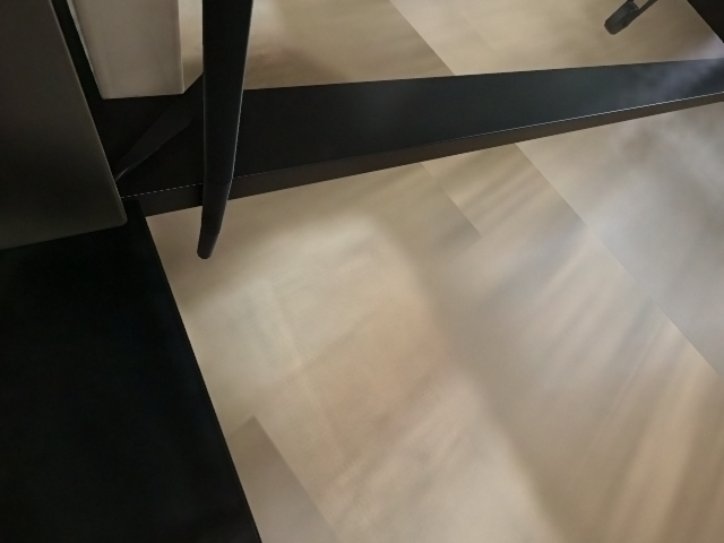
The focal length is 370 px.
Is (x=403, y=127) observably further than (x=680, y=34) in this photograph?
No

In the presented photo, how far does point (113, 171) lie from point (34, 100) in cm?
6.0

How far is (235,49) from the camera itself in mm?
99

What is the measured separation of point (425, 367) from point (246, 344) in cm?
15.9

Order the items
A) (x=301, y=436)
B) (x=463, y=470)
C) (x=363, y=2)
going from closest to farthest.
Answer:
(x=301, y=436)
(x=463, y=470)
(x=363, y=2)

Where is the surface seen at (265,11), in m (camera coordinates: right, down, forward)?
(-0.118, -0.317, 0.451)

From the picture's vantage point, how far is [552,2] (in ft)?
2.541

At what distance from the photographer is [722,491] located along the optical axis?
0.400 metres

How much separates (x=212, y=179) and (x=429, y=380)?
25.7 centimetres

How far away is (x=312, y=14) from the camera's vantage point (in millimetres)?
481

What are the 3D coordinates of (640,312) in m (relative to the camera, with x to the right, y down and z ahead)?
(0.356, 0.053, 0.472)

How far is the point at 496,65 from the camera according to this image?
23.31 inches

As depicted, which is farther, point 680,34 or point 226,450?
point 680,34

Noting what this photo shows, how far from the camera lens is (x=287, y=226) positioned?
0.343 metres

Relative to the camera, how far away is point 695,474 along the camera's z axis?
396 millimetres

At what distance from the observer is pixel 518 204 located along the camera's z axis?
0.473 meters

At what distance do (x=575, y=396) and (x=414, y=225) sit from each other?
0.796 ft

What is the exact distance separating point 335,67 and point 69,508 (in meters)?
0.474

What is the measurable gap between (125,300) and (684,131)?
3.292 feet

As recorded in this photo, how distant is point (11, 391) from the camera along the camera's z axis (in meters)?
0.124

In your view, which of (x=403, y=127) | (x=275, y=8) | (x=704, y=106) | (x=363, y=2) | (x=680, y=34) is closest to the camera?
(x=403, y=127)

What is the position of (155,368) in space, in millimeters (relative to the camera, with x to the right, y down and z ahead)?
(-79, 37, 142)

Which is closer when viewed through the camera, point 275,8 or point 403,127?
point 403,127
